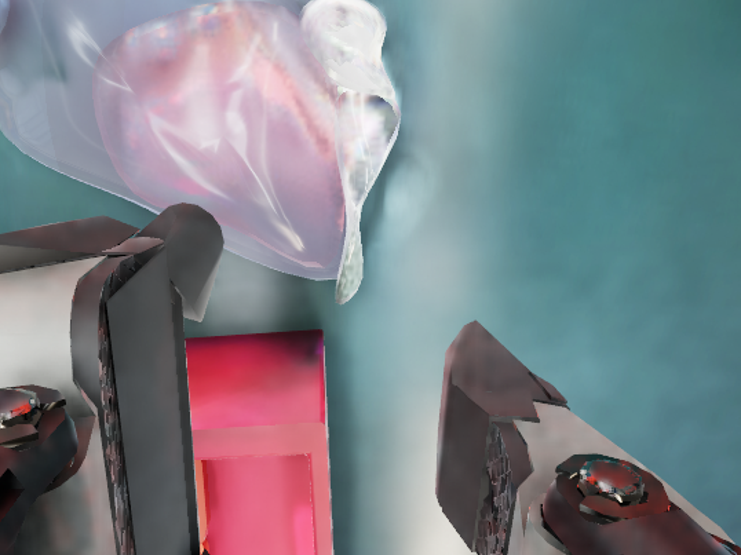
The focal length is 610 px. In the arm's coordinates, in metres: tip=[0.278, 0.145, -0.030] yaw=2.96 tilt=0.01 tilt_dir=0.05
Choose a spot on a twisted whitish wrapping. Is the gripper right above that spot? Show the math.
Twisted whitish wrapping: at (360, 141)
Where the gripper would land: (323, 262)
Offset right in the image ≈ 0.008 m
Offset up in the image ≈ 0.032 m
Image right, in the arm's axes = (cos(yaw), sin(yaw)) = (cos(2.96), sin(2.96)) = (-0.984, 0.181)
Image up, in the arm's axes = (-sin(yaw), cos(yaw)) = (-0.181, -0.984)
Move = offset right * image right + offset up * image up = 0.008 * (-0.984, 0.181) + 0.032 * (-0.181, -0.984) = (-0.014, -0.030) m
New position = tip + move = (0.278, 0.145) + (-0.014, -0.030) = (0.264, 0.115) m
Distance to move = sqrt((-0.014)^2 + (-0.030)^2) = 0.033 m
Lined up (within 0.02 m)? 0.033 >= 0.02, so no
